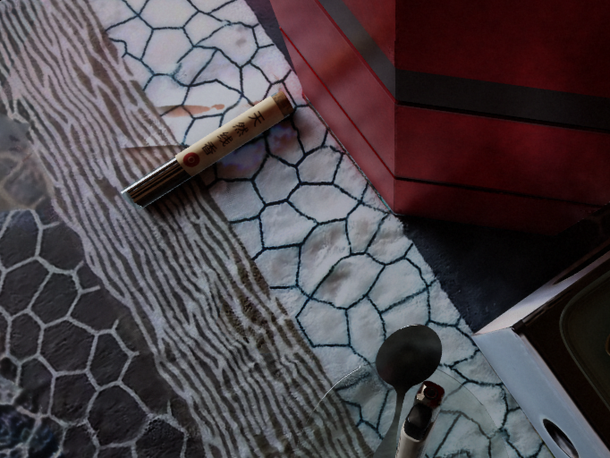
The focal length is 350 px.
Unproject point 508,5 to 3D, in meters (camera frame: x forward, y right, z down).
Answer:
(0.082, 0.049, -0.050)

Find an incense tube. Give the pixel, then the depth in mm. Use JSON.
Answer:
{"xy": [196, 156], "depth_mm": 262}

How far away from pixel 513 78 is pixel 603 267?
0.332 ft

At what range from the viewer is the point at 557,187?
14.3 cm

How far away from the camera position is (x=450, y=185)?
17.2cm

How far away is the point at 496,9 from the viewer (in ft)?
0.274

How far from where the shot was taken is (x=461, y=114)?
4.75 inches

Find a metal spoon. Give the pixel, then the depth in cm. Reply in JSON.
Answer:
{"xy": [424, 353], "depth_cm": 12.7}

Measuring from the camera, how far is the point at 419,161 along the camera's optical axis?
158 millimetres

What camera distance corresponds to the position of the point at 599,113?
0.098 m

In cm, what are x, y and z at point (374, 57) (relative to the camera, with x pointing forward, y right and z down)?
(12.4, 2.7, -5.3)

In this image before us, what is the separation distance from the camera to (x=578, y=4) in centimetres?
7.5

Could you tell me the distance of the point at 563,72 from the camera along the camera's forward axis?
91 millimetres
